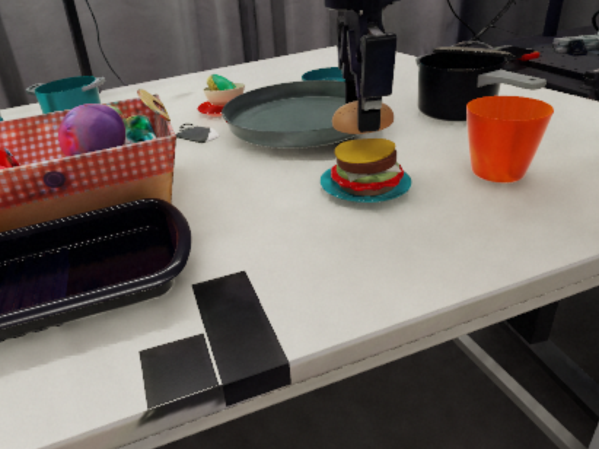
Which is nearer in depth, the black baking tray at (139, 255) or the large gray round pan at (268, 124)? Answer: the black baking tray
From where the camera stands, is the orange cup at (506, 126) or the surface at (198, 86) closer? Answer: the orange cup at (506, 126)
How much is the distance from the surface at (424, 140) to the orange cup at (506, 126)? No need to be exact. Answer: 16 cm
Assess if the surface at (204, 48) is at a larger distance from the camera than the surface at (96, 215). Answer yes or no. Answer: yes
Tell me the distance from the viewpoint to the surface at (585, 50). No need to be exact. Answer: 89 cm
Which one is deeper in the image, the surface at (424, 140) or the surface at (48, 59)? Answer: the surface at (48, 59)
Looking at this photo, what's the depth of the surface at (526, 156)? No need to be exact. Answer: 49 cm
